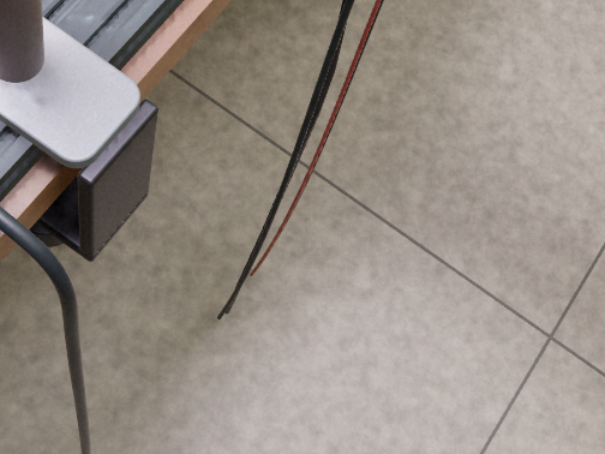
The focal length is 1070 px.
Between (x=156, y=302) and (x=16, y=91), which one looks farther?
(x=156, y=302)

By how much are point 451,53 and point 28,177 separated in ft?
3.342

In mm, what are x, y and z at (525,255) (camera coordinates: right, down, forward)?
(272, 34, 1312)

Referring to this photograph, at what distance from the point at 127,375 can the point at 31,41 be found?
0.801 metres

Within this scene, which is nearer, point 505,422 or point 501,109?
point 505,422

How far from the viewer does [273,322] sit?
1224 millimetres

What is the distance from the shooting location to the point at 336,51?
66.2cm

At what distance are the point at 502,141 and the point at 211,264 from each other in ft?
1.347

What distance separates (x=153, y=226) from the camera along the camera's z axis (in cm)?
123.9

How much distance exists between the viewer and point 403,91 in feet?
4.478

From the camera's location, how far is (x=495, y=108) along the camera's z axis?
1.381 meters

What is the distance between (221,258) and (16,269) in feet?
0.753

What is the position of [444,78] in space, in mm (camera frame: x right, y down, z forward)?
(183, -191, 1383)

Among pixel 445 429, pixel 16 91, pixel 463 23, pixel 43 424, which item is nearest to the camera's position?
pixel 16 91

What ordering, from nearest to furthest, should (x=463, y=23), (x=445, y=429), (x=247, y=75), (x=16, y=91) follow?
(x=16, y=91), (x=445, y=429), (x=247, y=75), (x=463, y=23)

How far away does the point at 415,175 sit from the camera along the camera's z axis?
4.346 ft

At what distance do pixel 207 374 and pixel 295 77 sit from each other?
15.55 inches

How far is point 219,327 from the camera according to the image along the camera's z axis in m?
1.210

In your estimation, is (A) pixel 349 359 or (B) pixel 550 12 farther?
(B) pixel 550 12

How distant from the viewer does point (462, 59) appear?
1.399 metres

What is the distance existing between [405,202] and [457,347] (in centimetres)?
18.8

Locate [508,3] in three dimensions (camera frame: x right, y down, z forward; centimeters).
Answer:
(27.7, -30.1, 144.5)

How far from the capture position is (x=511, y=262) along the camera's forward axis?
4.284 feet
